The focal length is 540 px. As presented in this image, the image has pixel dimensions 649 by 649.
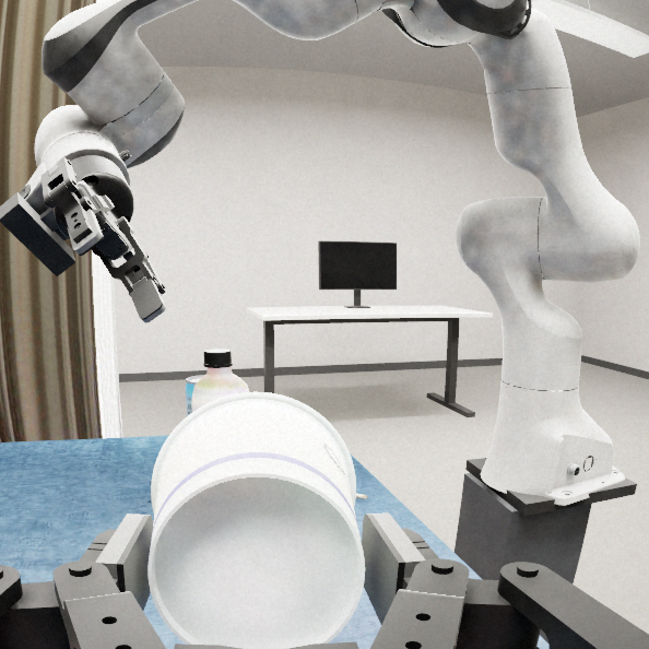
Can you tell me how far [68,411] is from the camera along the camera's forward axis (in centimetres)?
90.9

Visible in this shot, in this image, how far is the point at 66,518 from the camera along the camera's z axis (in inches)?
22.28

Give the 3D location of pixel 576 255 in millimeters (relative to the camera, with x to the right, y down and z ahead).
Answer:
(311, -88, 614)

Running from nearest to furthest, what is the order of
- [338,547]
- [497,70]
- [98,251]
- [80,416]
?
[338,547]
[98,251]
[497,70]
[80,416]

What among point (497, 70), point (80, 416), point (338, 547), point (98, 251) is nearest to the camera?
point (338, 547)

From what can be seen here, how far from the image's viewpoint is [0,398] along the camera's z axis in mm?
843

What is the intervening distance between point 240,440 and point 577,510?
67.0 cm

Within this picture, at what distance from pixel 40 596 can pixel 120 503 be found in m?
0.59

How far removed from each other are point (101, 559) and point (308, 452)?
2.64 inches

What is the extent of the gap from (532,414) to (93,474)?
0.62 m

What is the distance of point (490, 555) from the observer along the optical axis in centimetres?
67.3

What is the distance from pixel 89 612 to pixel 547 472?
670mm

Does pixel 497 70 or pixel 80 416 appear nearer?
pixel 497 70

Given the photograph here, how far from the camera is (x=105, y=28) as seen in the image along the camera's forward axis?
1.413 feet

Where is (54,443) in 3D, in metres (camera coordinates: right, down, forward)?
(-0.470, 0.205, 0.841)

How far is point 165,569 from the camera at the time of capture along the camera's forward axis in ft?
0.39

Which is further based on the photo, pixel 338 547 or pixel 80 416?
pixel 80 416

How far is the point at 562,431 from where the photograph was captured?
0.64m

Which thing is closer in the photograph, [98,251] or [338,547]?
[338,547]

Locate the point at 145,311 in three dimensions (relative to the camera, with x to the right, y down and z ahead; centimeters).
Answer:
(-14.1, -1.1, 40.9)

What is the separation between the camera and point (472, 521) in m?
0.73

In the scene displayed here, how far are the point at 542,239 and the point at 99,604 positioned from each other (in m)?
0.66

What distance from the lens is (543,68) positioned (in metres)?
0.55
